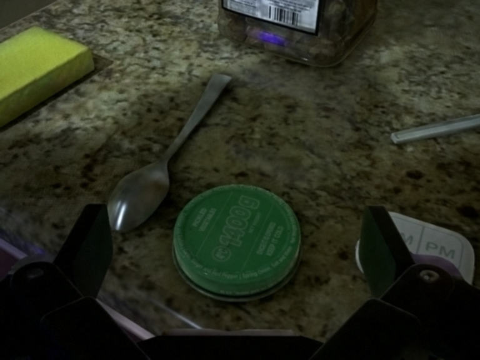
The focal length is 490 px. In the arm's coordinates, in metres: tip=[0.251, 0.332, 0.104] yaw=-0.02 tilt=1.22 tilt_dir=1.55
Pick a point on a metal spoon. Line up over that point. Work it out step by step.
Metal spoon: pixel (125, 202)
Going straight down, the gripper lands at: (235, 332)
Error right in the picture ≈ -0.066 m
Error up in the picture ≈ 0.078 m
Picture right, in the arm's axes = (cos(yaw), sin(yaw)) = (cos(-0.02), sin(-0.02)) = (1.000, -0.020)
Picture up, in the arm's axes = (-sin(yaw), cos(yaw)) = (0.020, 1.000)
Move = error right × picture right + error up × picture up = -0.066 × (1.000, -0.020) + 0.078 × (0.020, 1.000) = (-0.064, 0.079) m
Goal = tip + move = (0.251, 0.332) + (-0.064, 0.079) = (0.187, 0.411) m
Distance to move = √((-0.064)² + 0.079²) = 0.102 m
Lined up to begin with (within 0.02 m)? 0.102 ≥ 0.02, so no
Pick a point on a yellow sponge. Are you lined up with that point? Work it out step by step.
Yellow sponge: pixel (48, 62)
Going straight down, the gripper lands at: (235, 332)
Error right in the picture ≈ -0.148 m
Error up in the picture ≈ 0.219 m
Picture right, in the arm's axes = (cos(yaw), sin(yaw)) = (cos(-0.02), sin(-0.02)) = (1.000, -0.020)
Picture up, in the arm's axes = (-sin(yaw), cos(yaw)) = (0.020, 1.000)
Move = error right × picture right + error up × picture up = -0.148 × (1.000, -0.020) + 0.219 × (0.020, 1.000) = (-0.144, 0.222) m
Goal = tip + move = (0.251, 0.332) + (-0.144, 0.222) = (0.107, 0.554) m
Distance to move = √((-0.144)² + 0.222²) = 0.265 m
Lined up (within 0.02 m)? 0.265 ≥ 0.02, so no
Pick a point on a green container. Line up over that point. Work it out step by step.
Green container: pixel (247, 222)
Going straight down, the gripper lands at: (235, 332)
Error right in the picture ≈ 0.007 m
Error up in the picture ≈ 0.059 m
Picture right, in the arm's axes = (cos(yaw), sin(yaw)) = (cos(-0.02), sin(-0.02)) = (1.000, -0.020)
Picture up, in the arm's axes = (-sin(yaw), cos(yaw)) = (0.020, 1.000)
Move = error right × picture right + error up × picture up = 0.007 × (1.000, -0.020) + 0.059 × (0.020, 1.000) = (0.008, 0.059) m
Goal = tip + move = (0.251, 0.332) + (0.008, 0.059) = (0.259, 0.391) m
Distance to move = √(0.008² + 0.059²) = 0.060 m
Lined up to begin with (within 0.02 m)? 0.060 ≥ 0.02, so no
